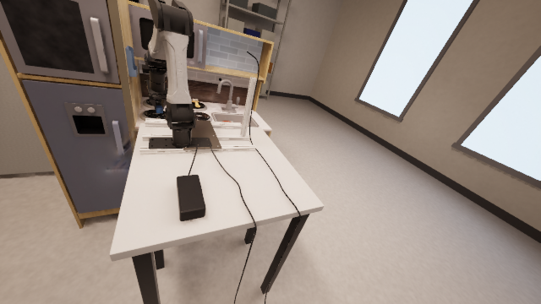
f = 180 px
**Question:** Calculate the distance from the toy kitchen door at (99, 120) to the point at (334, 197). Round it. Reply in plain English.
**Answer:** The straight-line distance between the toy kitchen door at (99, 120) and the point at (334, 197) is 169 centimetres.

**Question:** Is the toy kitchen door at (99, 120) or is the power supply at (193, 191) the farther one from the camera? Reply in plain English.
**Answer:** Of the two, the toy kitchen door at (99, 120) and the power supply at (193, 191), the farther is the toy kitchen door.

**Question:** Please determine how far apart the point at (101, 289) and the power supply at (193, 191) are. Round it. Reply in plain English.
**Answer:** The direct distance between the point at (101, 289) and the power supply at (193, 191) works out to 78 centimetres.

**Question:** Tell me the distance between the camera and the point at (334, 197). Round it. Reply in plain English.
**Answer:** Along the camera's viewing axis, the point at (334, 197) is 170 centimetres out.

